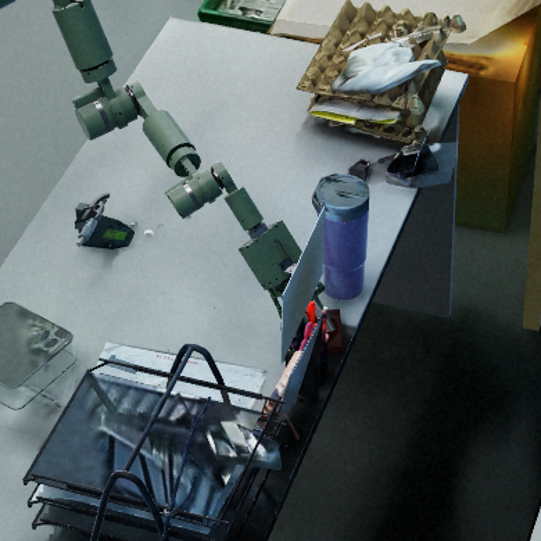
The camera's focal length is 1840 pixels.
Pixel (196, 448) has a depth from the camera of 3.05 meters.
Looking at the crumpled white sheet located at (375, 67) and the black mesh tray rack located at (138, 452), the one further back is the crumpled white sheet.
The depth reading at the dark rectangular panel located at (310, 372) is 3.31 meters.
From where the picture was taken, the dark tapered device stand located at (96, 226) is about 3.73 meters away.
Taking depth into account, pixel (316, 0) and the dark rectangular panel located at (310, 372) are 1.53 meters apart.
